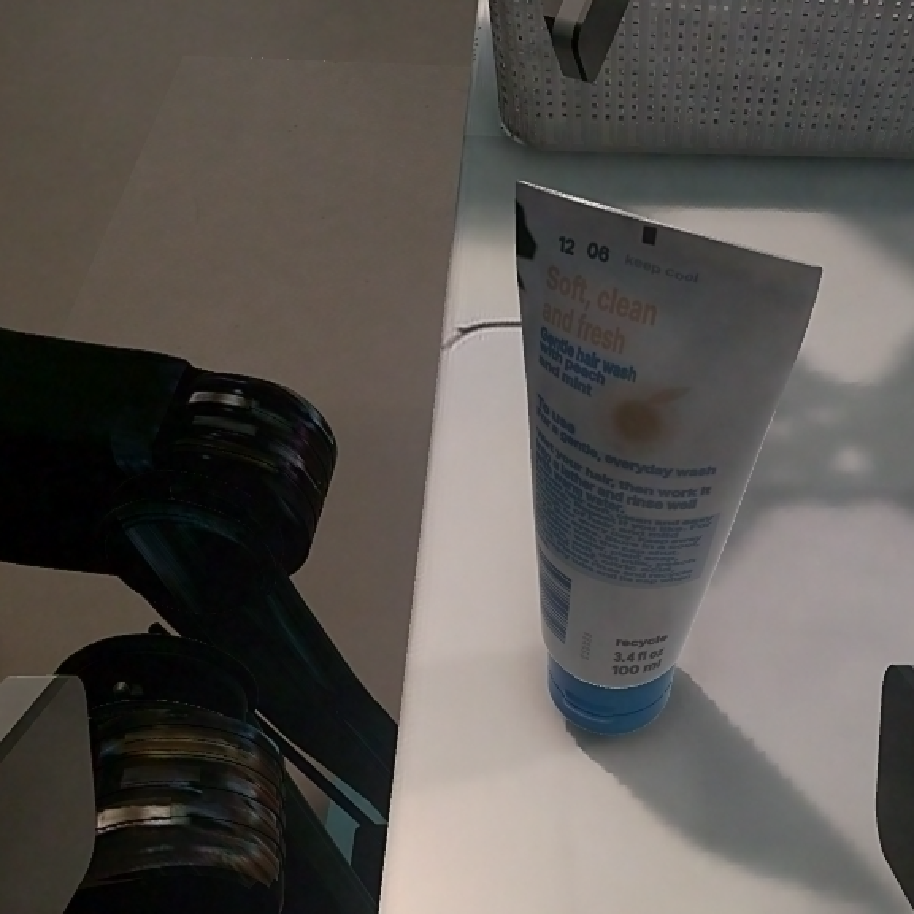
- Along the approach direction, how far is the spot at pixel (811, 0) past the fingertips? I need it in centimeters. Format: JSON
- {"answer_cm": 35.0}
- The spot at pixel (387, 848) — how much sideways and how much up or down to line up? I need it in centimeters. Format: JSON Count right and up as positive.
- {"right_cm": -2.6, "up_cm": -10.2}
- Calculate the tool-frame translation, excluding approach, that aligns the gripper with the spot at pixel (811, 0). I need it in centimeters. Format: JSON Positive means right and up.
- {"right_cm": 11.2, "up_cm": 11.5}
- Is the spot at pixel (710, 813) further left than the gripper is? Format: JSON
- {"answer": false}
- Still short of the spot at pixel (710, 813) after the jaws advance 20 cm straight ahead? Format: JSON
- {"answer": false}
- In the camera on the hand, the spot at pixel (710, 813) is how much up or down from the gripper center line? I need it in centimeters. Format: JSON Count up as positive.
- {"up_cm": -9.7}
